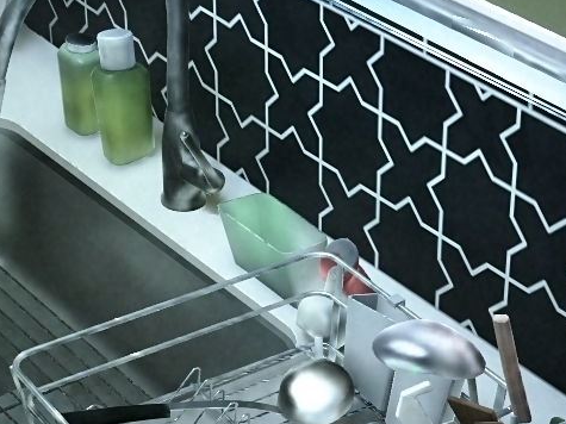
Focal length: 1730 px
Using depth, how far is the metal ladle at column 429, row 347 from the spot at column 234, row 53? Tell me briefly.
Answer:
About 2.8 ft apart.
Which would the camera see as farther away: the green soap bottle at column 135, row 116 or the spot at column 492, row 312? Answer in a sentence.
Answer:
The green soap bottle at column 135, row 116, it's more distant.
What's the camera depth reading for the metal ladle at column 429, row 347? Answer in a sentence.
Answer:
I'd estimate 4.5 ft.
Depth of the spot at column 95, row 222 minus depth of the spot at column 322, row 300? Tell me briefly.
Answer:
About 1.1 ft further away.
Estimate how far from the lens the spot at column 485, row 316 is. Tell me briefly.
Answer:
Roughly 6.2 ft from the viewpoint.
What's the depth of the spot at column 234, row 53 in this frame? Tell me briefly.
Answer:
Looks like 7.1 ft.
